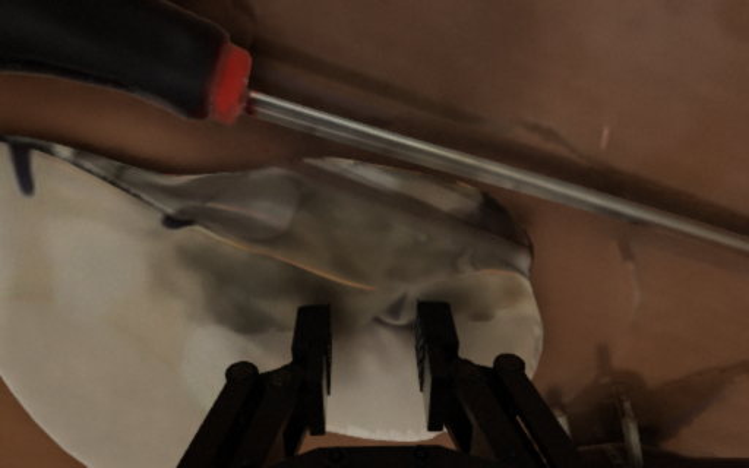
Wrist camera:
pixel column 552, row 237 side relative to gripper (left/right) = right
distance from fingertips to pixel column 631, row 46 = 94 mm
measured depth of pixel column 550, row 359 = 200 mm
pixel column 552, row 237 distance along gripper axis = 8 mm
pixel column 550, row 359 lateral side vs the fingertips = right
